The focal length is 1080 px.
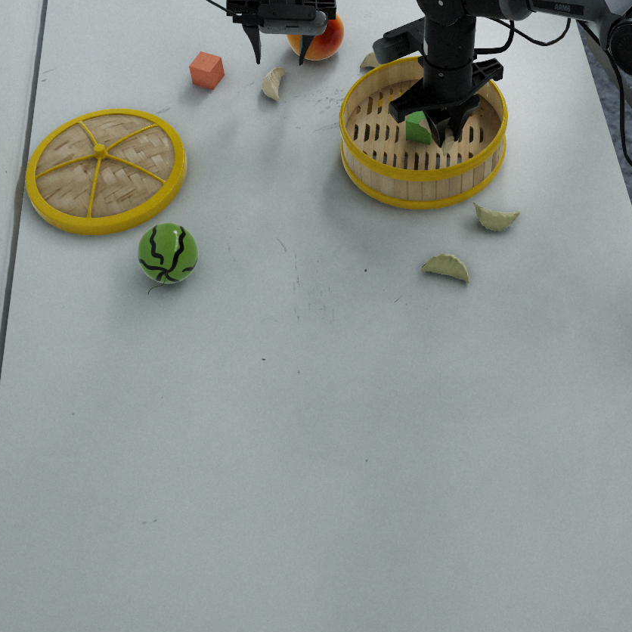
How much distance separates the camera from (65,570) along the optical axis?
114.8cm

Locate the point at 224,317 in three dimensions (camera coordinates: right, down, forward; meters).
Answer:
(-0.112, 0.002, 1.324)

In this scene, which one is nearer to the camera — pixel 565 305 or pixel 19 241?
pixel 565 305

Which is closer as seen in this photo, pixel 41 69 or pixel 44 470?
pixel 44 470

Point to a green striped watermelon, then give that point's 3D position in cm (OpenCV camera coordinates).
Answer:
[176,246], at (-16.8, -8.3, 130.8)

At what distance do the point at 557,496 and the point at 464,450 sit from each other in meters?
0.11

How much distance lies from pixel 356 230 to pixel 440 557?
454 mm

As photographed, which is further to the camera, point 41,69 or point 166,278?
point 41,69

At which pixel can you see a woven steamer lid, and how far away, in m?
[69, 166], 1.451 m

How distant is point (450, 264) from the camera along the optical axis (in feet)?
4.32

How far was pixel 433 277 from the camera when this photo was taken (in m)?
1.33

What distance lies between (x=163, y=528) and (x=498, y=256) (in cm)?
52.5

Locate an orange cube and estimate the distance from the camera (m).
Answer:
[207, 69], 1.537 m

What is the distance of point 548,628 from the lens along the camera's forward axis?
106.8 cm

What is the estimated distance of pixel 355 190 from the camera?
1.43 metres

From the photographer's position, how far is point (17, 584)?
1.14 meters

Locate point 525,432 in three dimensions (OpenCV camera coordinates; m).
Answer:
(0.231, 0.129, 1.198)

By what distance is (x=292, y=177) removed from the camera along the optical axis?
4.757 ft

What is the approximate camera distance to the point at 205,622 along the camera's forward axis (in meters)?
1.10

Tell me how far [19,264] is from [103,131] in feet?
0.73
